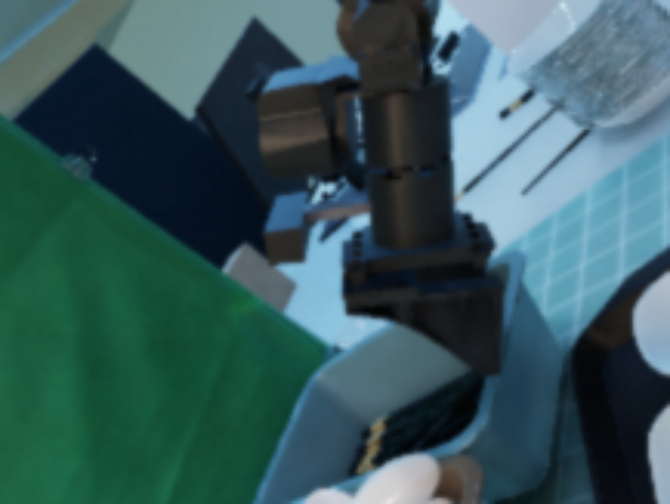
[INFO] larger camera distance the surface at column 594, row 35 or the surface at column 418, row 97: The surface at column 594, row 35
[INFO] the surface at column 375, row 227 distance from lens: 0.530m
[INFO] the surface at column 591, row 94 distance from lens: 0.875m
